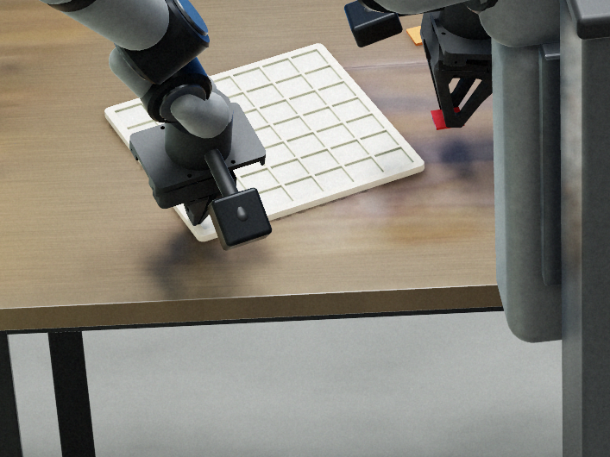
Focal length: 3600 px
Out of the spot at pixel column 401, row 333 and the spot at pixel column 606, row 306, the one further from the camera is the spot at pixel column 401, row 333.
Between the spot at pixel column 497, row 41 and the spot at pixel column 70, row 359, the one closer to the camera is the spot at pixel column 497, row 41.
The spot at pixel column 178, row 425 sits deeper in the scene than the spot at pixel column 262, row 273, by 0.98 meters.
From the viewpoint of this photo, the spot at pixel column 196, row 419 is 4.07 meters away.
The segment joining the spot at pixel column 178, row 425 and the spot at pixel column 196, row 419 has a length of 0.02 meters.
